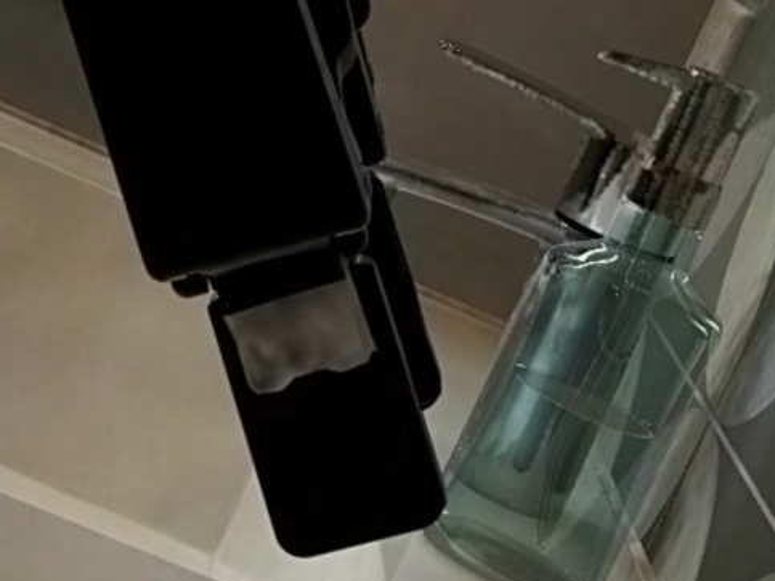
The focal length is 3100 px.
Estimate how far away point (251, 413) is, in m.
0.404
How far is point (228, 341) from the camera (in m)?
0.401
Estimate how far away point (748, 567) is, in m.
1.092
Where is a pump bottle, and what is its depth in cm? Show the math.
Pixel: (612, 334)
Edges: (495, 360), (670, 443)
Span in the image = √((670 − 495)² + (443 − 360)²) = 194 px
True span ≈ 6.9 cm
Depth = focal length × true span ÷ span in the image = 3100 × 6.9 ÷ 194 = 110.3 cm
